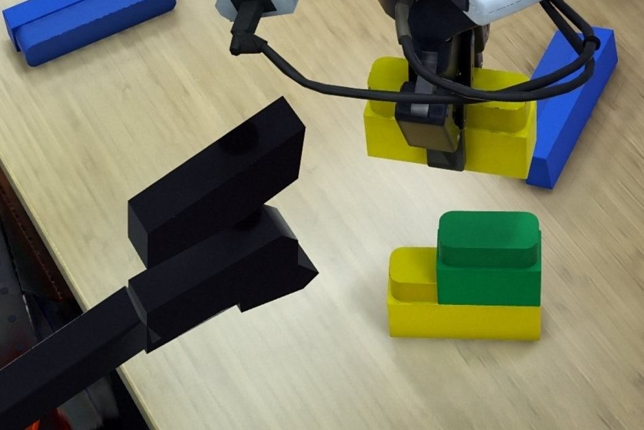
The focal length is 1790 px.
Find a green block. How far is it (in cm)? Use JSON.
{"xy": [469, 271], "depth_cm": 108.7}
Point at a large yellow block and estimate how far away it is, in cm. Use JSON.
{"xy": [455, 321], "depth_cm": 113.0}
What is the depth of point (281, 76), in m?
1.31
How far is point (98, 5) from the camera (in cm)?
134.2
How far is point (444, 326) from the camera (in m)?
1.14
